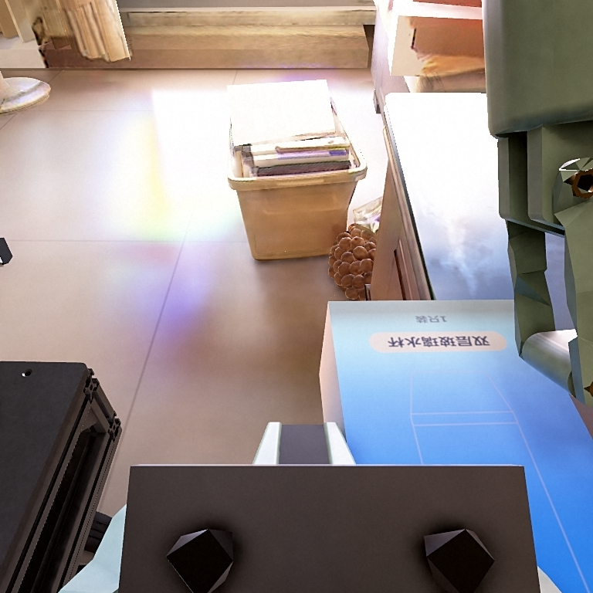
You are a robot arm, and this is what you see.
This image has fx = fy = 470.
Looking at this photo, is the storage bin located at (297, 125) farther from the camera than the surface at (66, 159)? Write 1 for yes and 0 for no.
0
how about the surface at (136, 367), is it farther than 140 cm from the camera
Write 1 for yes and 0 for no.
0
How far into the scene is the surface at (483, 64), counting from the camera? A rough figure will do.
93 cm.
